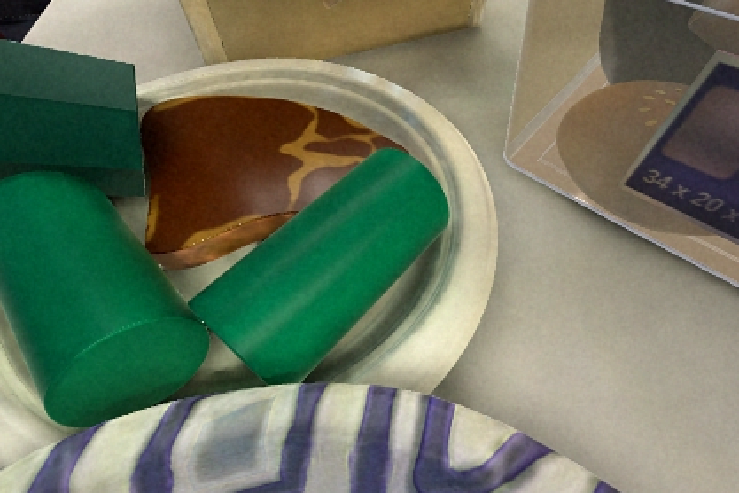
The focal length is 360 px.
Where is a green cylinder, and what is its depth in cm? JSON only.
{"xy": [259, 295], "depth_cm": 7.0}
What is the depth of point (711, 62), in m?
0.073
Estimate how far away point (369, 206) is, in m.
0.082
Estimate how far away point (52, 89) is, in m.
0.088
